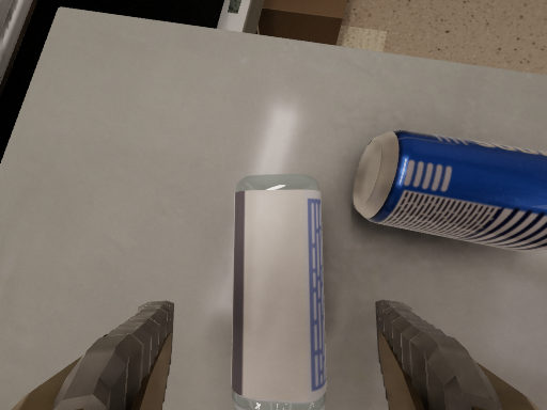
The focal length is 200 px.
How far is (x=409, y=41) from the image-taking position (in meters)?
1.111

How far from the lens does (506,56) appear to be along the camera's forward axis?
1.060 metres

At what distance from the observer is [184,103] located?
20.1 centimetres

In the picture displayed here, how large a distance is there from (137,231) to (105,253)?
0.037m

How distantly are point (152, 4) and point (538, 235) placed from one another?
0.703 meters

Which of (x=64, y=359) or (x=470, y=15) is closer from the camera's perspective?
(x=64, y=359)

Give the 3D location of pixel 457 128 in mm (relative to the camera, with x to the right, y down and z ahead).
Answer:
(161, -67, 178)

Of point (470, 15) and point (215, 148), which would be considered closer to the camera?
point (215, 148)

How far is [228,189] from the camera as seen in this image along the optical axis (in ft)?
0.616

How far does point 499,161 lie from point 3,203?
406mm

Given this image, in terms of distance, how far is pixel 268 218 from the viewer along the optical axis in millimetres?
122

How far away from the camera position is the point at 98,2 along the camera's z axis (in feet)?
1.141

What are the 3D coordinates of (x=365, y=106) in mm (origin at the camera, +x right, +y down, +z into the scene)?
(85, -91, 186)

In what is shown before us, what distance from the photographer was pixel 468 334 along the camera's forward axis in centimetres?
16.0

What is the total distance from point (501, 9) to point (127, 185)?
1.932 meters

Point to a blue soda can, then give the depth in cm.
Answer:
(500, 198), 10.9 cm

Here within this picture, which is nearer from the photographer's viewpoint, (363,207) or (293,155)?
(363,207)

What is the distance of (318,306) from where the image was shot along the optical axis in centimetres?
11.8

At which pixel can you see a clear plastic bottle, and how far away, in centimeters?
(281, 312), 11.5 centimeters
